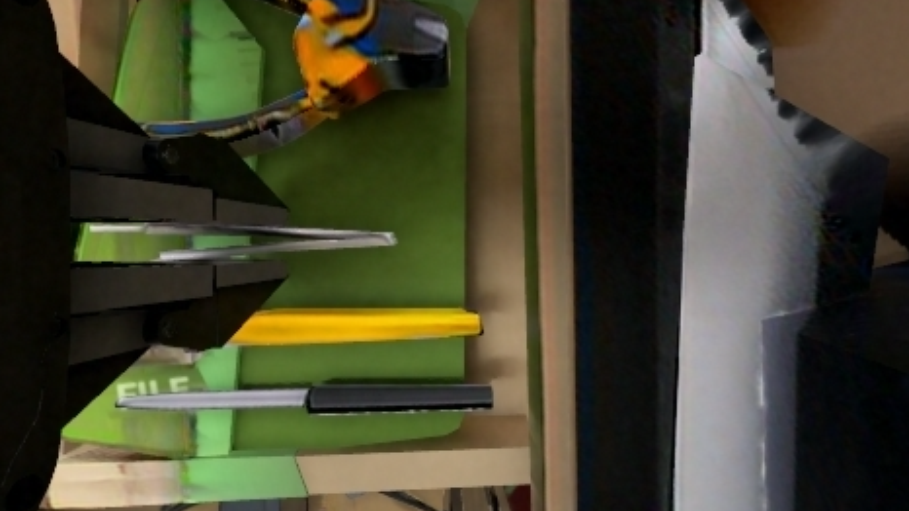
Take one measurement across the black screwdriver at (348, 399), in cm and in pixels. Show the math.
Actual size ~ 14.0 cm
Opposite edges: (117, 399), (493, 399)
Size in pixels = 493 - 117 = 376 px
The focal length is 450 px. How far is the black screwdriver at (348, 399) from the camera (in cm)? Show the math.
Depth = focal length * actual size / size in pixels = 450 * 14.0 / 376 = 16.8 cm
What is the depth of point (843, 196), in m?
0.12
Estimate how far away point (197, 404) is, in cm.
17.0
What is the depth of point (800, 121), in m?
0.11
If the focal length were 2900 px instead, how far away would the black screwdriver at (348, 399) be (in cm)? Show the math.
Depth = focal length * actual size / size in pixels = 2900 * 14.0 / 376 = 108.0 cm
